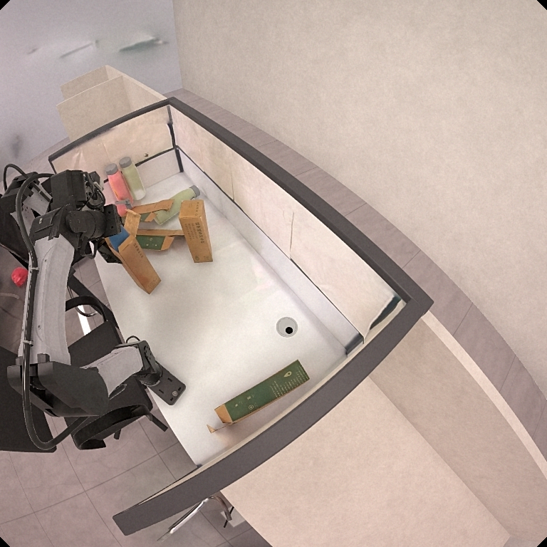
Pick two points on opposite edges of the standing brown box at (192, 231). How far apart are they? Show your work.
Real size ≈ 6.9 cm
Opposite edges: (183, 233), (207, 229)
Size in the image = sqrt((207 - 183)^2 + (233 - 229)^2) = 24 px
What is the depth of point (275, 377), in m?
0.57
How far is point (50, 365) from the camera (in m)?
0.20
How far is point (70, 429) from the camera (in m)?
0.24
